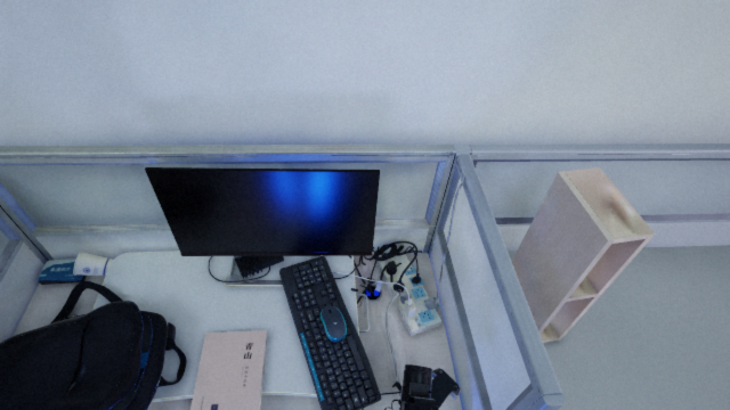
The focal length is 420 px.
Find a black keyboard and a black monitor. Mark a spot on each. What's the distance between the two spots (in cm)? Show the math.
Black keyboard: pixel (337, 379), depth ≈ 104.3 cm
Black monitor: pixel (248, 226), depth ≈ 111.1 cm
Gap in the image plane ≈ 45.2 cm
Depth gap = 111.1 - 104.3 = 6.8 cm
Straight-line distance = √(gap in the image plane² + depth gap²) = √(45.2² + 6.8²) = 45.7 cm
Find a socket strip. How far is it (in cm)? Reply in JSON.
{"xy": [412, 312], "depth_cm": 120.6}
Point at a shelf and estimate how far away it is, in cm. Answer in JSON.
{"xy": [553, 252], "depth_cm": 102.9}
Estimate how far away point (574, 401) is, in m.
1.113
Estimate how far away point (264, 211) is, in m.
1.074
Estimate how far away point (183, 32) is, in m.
0.867
